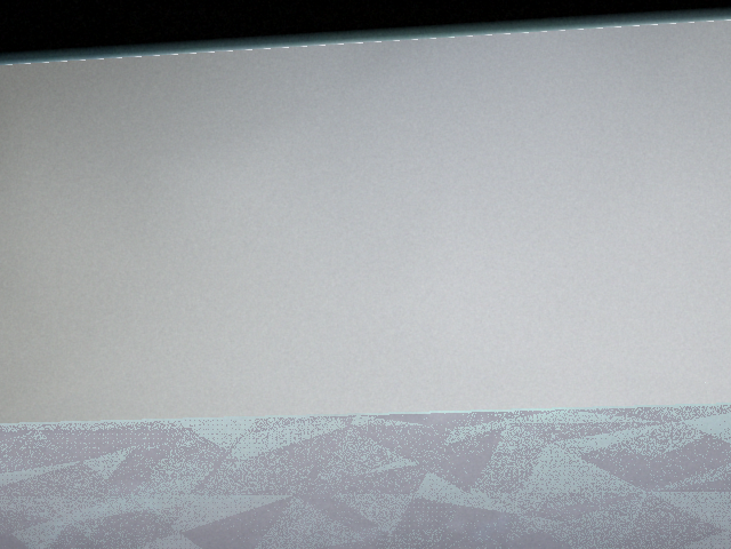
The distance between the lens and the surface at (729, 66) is 46.4 centimetres.
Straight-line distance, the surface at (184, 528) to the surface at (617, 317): 8.4 centimetres.
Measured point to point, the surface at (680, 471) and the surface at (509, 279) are 5.0 centimetres apart.
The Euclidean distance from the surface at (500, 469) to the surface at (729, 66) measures 7.6 centimetres.
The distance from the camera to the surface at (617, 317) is 48.2 centimetres.
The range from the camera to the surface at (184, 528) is 45.4 centimetres.
